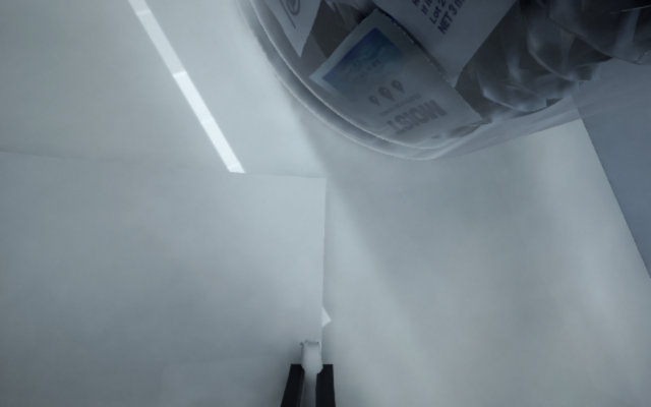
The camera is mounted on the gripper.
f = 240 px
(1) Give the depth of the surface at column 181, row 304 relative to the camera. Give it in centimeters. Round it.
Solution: around 11 centimeters
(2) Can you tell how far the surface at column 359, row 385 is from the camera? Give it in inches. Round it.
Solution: around 5 inches
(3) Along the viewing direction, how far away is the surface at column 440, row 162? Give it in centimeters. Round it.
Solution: around 16 centimeters
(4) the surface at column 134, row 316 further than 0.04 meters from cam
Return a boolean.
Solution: true
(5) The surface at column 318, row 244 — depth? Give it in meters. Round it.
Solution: around 0.13 meters
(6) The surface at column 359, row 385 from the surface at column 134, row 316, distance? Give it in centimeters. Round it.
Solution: around 12 centimeters
